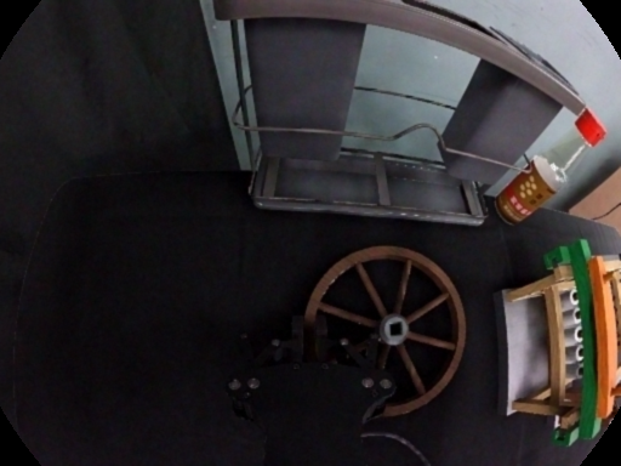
measured depth of the green wooden beam located at x=579, y=255 ... 9.2 cm
measured depth of the grey utensil holder located at x=394, y=12 ... 6.9 cm
measured depth of the spot at pixel x=147, y=142 ... 39.0 cm
measured depth of the wheel located at x=387, y=251 ... 19.3 cm
